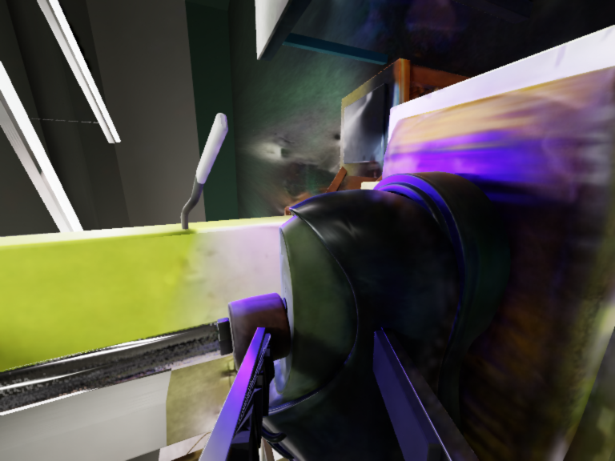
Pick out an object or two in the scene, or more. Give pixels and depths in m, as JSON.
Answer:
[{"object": "white rod", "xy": [220, 134], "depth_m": 0.170}]

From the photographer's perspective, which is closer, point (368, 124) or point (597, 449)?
point (597, 449)

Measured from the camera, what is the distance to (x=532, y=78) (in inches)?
5.21

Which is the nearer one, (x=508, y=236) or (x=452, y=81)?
(x=508, y=236)

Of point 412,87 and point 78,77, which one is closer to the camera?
point 412,87

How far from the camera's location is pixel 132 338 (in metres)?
0.342

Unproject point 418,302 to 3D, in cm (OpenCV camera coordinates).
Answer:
(4.7, 3.0, 10.3)

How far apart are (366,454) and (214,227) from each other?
0.317 metres

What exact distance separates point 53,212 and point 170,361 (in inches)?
47.77

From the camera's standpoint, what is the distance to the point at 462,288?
0.115 metres

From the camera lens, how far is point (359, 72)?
1.575 metres

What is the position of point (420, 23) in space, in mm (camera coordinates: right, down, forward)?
(518, -953, 1124)

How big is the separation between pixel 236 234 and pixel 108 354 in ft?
0.927

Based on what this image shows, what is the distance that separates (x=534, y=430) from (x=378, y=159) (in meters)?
0.743

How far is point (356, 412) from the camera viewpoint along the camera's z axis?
11.6 centimetres

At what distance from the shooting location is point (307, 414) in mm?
118

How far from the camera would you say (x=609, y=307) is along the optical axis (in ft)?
0.349

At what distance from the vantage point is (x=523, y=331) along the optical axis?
0.409 ft
